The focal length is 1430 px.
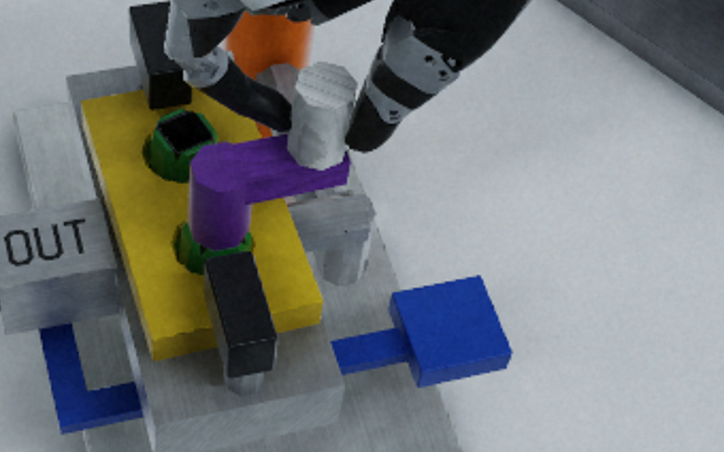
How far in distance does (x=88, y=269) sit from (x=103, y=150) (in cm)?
4.5

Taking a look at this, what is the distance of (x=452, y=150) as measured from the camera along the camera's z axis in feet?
2.15

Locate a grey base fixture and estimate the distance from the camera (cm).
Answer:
(245, 429), 47.5 cm

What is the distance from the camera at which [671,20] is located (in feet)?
2.30

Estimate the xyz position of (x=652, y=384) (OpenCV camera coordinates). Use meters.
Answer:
(0.120, 0.066, 0.593)

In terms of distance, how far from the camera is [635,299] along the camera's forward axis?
0.62 metres

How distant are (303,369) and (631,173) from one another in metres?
0.25

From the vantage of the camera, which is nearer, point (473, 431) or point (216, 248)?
point (216, 248)

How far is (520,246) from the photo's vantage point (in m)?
0.63

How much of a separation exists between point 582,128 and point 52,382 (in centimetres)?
29.1

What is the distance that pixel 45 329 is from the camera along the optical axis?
0.51 metres

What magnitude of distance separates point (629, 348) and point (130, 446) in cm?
21.2

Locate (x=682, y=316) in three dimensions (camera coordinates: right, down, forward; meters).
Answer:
(0.137, 0.039, 0.615)

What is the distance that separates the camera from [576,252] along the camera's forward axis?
629 mm

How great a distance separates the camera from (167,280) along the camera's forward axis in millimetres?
470

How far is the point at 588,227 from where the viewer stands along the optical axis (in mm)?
638

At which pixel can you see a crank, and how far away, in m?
(241, 178), 0.444 m

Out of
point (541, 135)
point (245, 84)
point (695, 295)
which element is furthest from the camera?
point (541, 135)

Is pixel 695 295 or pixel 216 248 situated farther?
pixel 695 295
